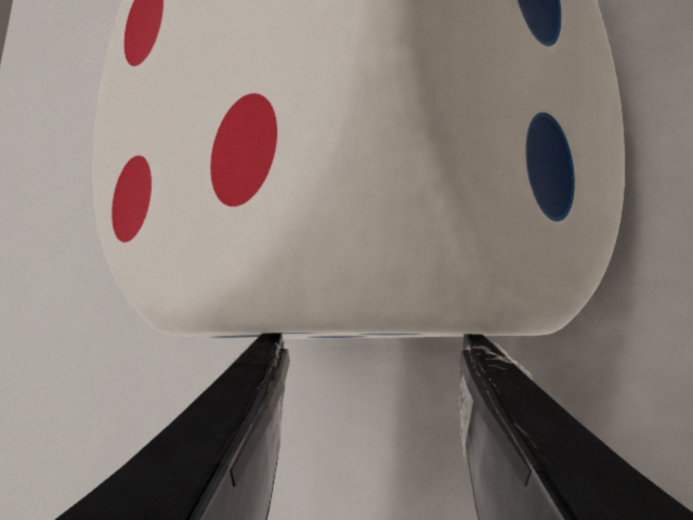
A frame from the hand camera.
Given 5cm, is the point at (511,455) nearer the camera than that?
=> No.
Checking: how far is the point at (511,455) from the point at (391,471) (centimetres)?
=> My estimate is 9.1cm.
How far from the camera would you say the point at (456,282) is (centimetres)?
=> Its depth is about 7.2cm.
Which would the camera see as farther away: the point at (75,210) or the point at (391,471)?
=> The point at (75,210) sits farther back.
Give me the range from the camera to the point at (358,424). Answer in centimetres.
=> It's about 16.5cm away.
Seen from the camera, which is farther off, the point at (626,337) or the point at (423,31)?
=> It's the point at (626,337).
